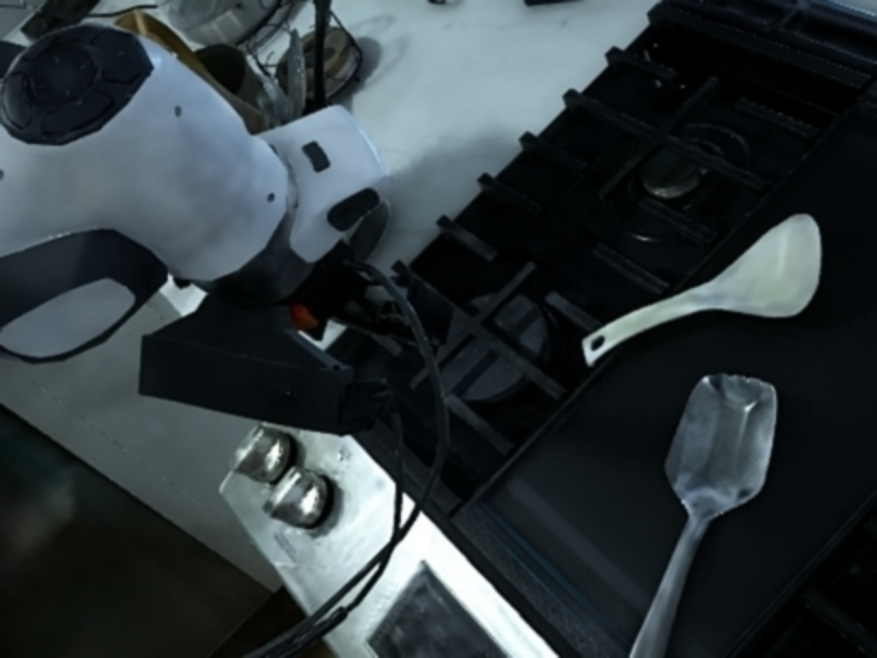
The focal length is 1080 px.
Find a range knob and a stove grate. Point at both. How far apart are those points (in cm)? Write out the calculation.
Range knob: at (305, 490), depth ≈ 91.8 cm
Stove grate: at (716, 31), depth ≈ 98.4 cm
Offset in the image plane ≈ 54.9 cm
Depth offset = 98.4 - 91.8 = 6.6 cm
Total distance = √(offset in the image plane² + depth offset²) = √(54.9² + 6.6²) = 55.3 cm
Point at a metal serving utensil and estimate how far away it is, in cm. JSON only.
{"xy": [723, 478], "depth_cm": 74.2}
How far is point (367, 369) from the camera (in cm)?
102.7
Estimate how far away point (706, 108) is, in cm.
102.5
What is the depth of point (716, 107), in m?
1.020
